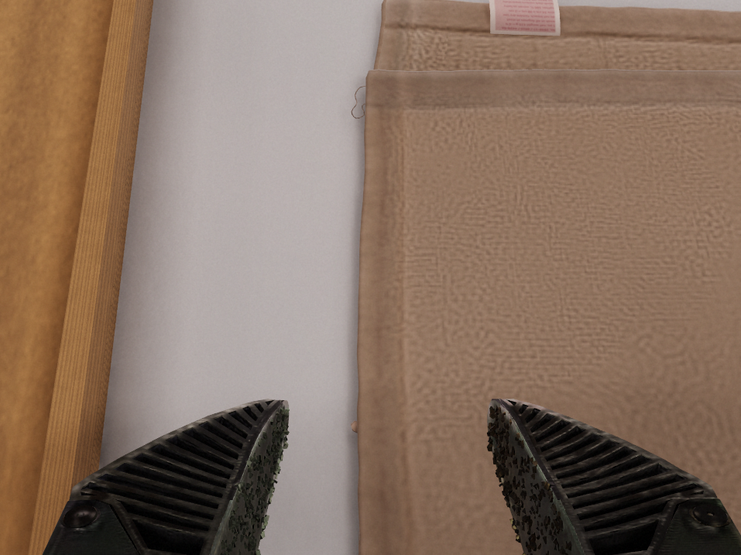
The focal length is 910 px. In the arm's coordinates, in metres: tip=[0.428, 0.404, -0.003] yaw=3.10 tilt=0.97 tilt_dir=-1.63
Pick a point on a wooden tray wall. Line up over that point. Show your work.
Wooden tray wall: at (80, 410)
Spot straight below the gripper: (375, 507)
Offset right in the image ≈ -0.078 m
Offset up in the image ≈ 0.017 m
Image right, in the arm's axes = (cos(yaw), sin(yaw)) = (cos(3.10), sin(3.10)) = (-0.999, 0.042)
Image up, in the arm's axes = (-sin(yaw), cos(yaw)) = (-0.042, -0.999)
Move = offset right × image right + offset up × image up = -0.078 × (-0.999, 0.042) + 0.017 × (-0.042, -0.999) = (0.077, -0.020) m
Goal = tip + move = (0.428, 0.404) + (0.077, -0.020) = (0.505, 0.384) m
Distance to move = √(0.077² + (-0.020)²) = 0.080 m
Lined up to begin with (within 0.02 m)? 0.080 ≥ 0.02, so no
